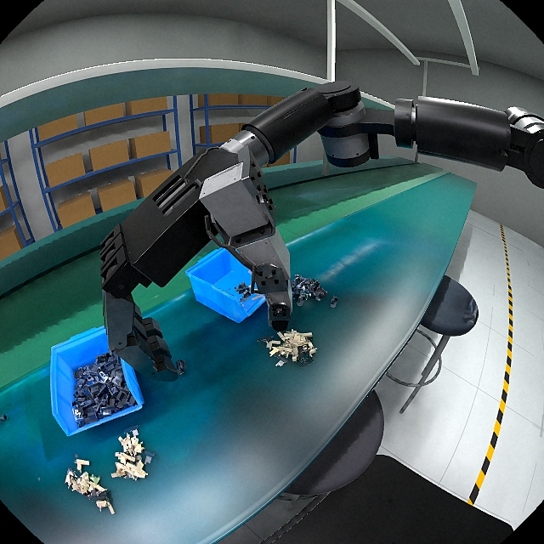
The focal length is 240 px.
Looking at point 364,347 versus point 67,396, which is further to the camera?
point 364,347

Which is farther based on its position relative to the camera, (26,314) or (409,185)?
(409,185)

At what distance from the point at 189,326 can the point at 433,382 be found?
123.6cm

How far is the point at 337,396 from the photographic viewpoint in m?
0.284

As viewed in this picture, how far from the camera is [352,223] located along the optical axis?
2.394ft

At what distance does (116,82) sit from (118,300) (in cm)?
36.7

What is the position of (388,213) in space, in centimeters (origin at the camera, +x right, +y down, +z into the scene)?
(43.3, -21.6, 81.9)

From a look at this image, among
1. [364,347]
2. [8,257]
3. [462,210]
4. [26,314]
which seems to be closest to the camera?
[364,347]

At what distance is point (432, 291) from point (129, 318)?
54.4 centimetres

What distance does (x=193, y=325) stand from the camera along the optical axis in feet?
1.270

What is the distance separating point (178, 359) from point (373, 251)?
512 millimetres

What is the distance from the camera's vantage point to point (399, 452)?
0.726 m

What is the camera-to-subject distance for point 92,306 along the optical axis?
42.8cm

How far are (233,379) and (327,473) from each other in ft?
0.852

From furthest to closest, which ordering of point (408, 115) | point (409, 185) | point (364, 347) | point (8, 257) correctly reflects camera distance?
point (409, 185), point (8, 257), point (364, 347), point (408, 115)

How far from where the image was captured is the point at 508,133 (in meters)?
0.131

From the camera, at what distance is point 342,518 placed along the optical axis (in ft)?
1.076

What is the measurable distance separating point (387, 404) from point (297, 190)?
3.488 ft

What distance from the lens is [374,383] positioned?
29.5 cm

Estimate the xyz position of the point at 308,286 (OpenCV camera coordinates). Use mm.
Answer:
(67, 28, 449)

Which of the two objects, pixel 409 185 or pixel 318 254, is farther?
pixel 409 185

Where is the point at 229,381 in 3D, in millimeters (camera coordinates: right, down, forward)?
(-58, 148, 305)

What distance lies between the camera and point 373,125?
23.0 centimetres
